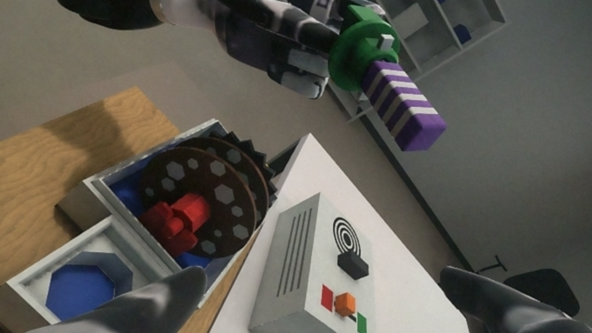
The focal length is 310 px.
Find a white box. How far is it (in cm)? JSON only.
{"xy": [303, 258], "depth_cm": 36.1}
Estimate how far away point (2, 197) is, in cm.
22.5
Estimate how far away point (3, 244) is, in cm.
21.3
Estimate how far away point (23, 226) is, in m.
0.227
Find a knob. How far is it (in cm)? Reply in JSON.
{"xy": [188, 207], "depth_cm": 25.3}
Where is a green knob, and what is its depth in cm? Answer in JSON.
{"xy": [372, 45], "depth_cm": 15.7}
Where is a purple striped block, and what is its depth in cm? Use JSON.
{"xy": [402, 95], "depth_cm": 14.0}
